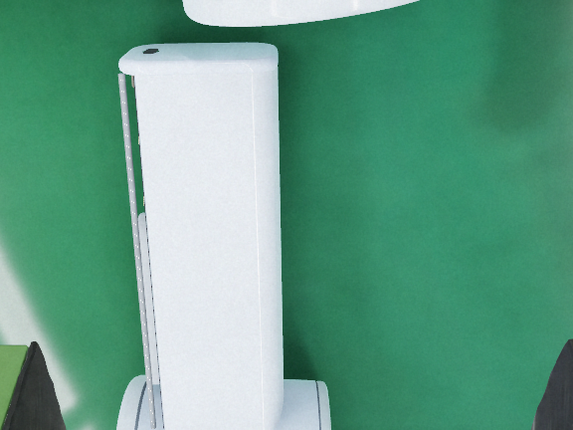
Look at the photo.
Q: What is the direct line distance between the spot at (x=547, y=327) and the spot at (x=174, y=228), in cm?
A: 12.4 centimeters.
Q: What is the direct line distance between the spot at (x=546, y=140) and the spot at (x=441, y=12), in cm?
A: 4.7 centimeters.
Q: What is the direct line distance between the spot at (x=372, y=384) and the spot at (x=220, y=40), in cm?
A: 12.1 centimeters.
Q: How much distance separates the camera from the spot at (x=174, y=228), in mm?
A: 188 millimeters.
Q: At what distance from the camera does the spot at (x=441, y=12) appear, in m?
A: 0.195 meters.
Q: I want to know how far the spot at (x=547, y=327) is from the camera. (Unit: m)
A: 0.238 meters.
